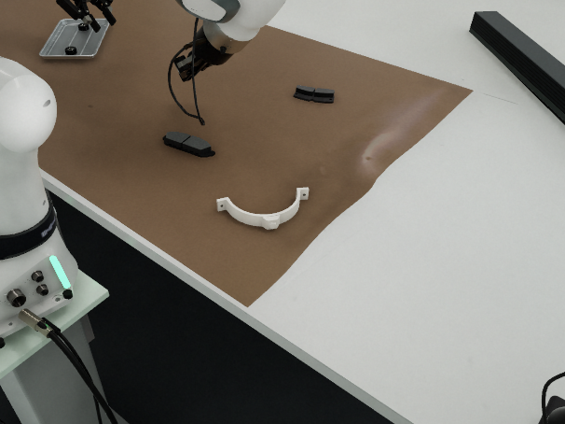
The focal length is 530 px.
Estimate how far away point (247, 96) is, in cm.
117.6
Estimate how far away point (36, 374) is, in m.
0.905
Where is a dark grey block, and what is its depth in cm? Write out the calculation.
Location: (189, 142)
Endpoints: (165, 135), (215, 152)
Size in the image = √((215 - 165)² + (152 - 135)²) = 53 px
Actual size ≈ 10.7 cm
Distance from the camera = focal length × actual size / size in the image = 530 × 10.7 / 53 = 107.0 cm
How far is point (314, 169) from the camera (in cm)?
97.7
